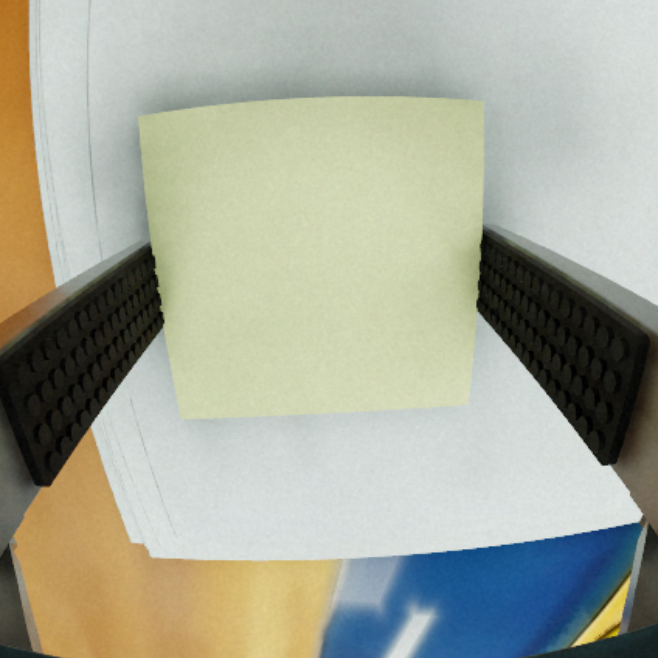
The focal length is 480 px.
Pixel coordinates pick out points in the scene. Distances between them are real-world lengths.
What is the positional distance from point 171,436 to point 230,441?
20mm

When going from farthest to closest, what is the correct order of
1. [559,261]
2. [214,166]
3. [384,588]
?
[384,588] → [214,166] → [559,261]

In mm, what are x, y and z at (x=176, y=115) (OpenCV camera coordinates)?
(-34, -48, 98)

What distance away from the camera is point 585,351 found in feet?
0.21

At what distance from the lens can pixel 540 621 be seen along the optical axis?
208 millimetres

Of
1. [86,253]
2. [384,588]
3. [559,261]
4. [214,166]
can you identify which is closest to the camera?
[559,261]

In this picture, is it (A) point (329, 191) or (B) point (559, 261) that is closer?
(B) point (559, 261)

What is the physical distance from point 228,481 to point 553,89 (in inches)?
6.20

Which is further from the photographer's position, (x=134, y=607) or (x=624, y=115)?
(x=134, y=607)

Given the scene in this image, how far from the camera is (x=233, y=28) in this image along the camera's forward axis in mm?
105

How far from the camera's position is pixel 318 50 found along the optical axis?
108mm

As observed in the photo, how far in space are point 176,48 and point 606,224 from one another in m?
0.13

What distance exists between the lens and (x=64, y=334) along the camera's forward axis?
6.6 cm

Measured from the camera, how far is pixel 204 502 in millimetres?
159

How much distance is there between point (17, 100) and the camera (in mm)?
114

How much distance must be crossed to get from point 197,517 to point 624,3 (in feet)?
0.72

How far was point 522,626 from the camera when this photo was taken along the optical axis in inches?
8.21

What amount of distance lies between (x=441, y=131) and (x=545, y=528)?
0.16m

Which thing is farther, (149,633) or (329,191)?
(149,633)

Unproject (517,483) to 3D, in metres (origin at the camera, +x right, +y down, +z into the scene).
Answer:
(0.068, 0.055, 0.159)

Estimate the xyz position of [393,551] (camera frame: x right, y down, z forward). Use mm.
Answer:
(26, 87, 174)

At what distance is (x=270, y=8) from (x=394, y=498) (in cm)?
15.6

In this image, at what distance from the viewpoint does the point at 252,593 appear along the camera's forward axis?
0.19m
